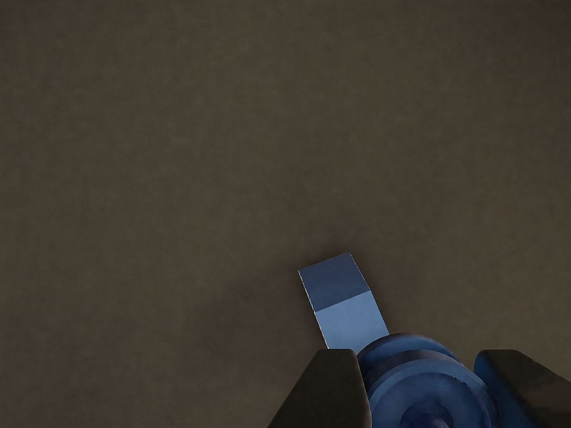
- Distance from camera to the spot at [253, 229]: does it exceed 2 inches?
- Yes.
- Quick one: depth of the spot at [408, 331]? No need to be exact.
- 13 centimetres.
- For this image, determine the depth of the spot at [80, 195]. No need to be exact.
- 13 centimetres.
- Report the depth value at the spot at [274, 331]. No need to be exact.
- 13 centimetres.
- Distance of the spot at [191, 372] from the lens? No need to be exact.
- 13 centimetres.
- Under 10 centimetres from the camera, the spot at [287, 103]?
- No.
